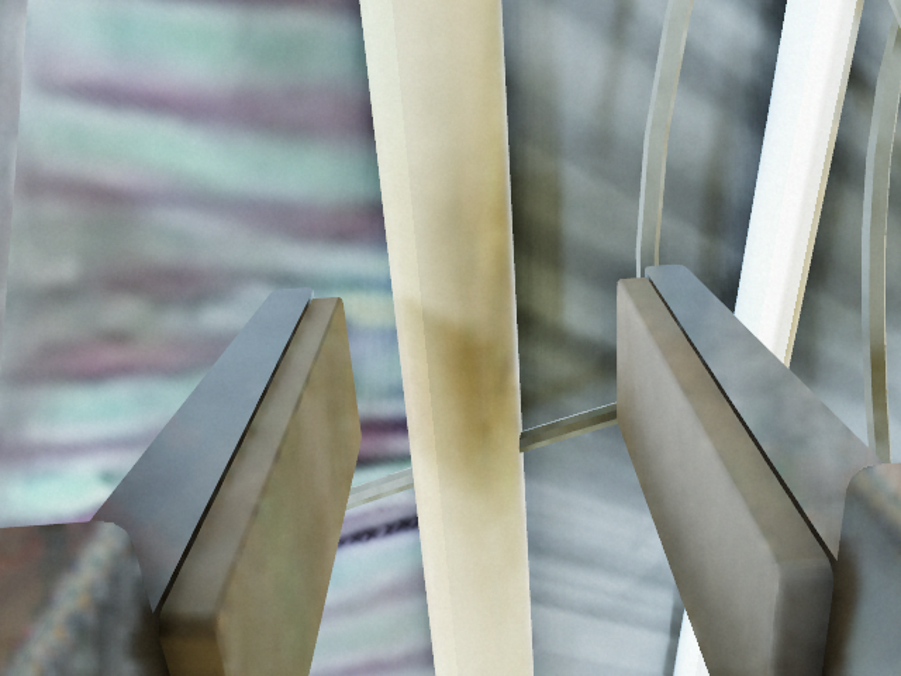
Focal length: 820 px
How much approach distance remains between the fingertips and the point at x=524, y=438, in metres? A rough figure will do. 0.01 m
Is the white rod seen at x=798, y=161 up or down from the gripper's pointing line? Up
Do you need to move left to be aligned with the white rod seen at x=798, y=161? No
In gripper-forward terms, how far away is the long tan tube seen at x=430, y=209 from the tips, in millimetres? 5 mm
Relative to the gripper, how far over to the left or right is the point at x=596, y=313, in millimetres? 15 mm to the right
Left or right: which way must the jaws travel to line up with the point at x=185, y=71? Left
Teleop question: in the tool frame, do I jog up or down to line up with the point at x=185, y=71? Up
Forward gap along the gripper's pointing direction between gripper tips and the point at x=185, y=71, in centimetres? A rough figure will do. 2 cm
